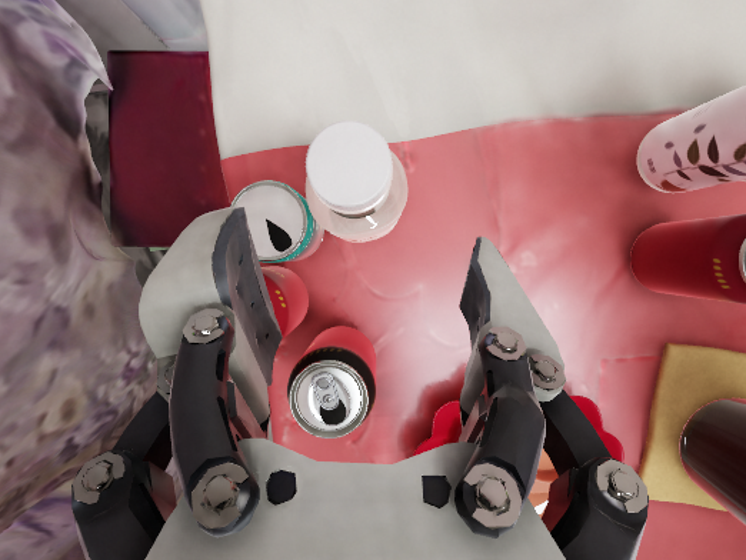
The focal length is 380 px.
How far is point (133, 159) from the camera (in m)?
0.609
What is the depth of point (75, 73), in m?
0.567
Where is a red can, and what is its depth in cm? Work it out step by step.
Pixel: (696, 247)
Endpoints: (726, 216), (726, 301)
Apparent span = 301 - 216 = 85 px
Physical span: about 6.4 cm
Depth = focal length * physical span / apparent span = 380 * 6.4 / 85 = 28.6 cm
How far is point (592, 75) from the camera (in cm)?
36.7
